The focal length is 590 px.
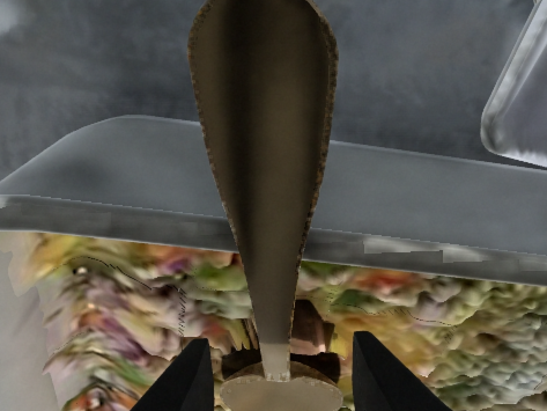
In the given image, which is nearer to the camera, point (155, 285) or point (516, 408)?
point (155, 285)

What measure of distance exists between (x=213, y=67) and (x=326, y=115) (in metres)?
0.016

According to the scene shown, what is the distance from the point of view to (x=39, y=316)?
167 millimetres

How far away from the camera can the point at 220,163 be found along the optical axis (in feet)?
0.273

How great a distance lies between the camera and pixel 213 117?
0.251 feet

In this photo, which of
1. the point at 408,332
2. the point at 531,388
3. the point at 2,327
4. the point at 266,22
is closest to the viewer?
the point at 266,22

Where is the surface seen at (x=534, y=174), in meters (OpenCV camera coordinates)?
(0.068, -0.008, 0.155)

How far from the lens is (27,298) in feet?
0.510

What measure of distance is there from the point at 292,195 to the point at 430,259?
32 millimetres

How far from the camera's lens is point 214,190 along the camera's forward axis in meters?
0.116

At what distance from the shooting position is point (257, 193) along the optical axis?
0.285 ft

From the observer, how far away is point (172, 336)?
0.589ft

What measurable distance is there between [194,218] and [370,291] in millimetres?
76

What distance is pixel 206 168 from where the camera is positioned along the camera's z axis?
12.4 centimetres

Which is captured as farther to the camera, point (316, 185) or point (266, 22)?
point (316, 185)

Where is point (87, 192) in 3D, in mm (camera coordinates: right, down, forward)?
(-34, -2, 107)

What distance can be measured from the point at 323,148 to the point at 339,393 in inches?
4.66

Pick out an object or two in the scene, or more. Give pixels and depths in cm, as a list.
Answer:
- metal spoon (275,101): 7.3 cm
